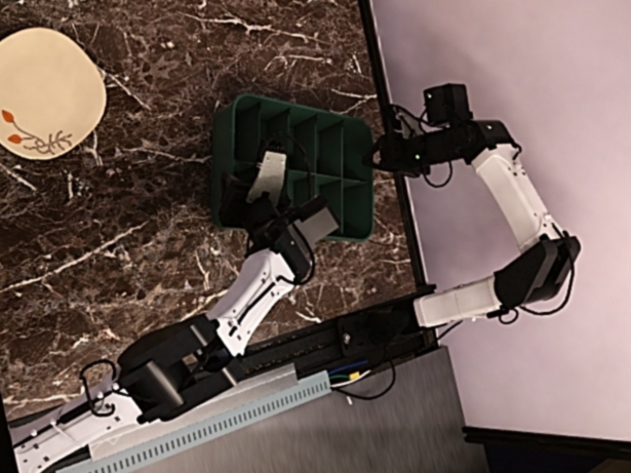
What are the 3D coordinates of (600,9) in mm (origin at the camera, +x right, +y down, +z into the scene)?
(463, -368, 1329)

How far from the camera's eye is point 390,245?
5.401 feet

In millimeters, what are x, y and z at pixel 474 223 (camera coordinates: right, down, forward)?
(312, -26, 1607)

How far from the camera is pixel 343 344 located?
1.52m

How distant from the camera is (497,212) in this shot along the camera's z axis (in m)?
1.56

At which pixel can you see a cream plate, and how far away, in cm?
[37, 109], 123.1 cm

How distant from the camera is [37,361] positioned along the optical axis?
1196mm

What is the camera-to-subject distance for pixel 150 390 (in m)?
0.96

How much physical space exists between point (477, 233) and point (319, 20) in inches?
20.43

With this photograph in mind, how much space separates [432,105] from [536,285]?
35.5cm

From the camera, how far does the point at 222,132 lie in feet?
4.54

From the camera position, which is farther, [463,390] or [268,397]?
[463,390]

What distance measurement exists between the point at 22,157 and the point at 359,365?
30.12 inches

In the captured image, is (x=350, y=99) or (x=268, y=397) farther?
(x=350, y=99)

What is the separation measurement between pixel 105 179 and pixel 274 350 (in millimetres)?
421

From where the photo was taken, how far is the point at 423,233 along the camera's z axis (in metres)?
1.72

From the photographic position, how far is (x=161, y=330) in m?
0.98

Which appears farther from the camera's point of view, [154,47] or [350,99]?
[350,99]
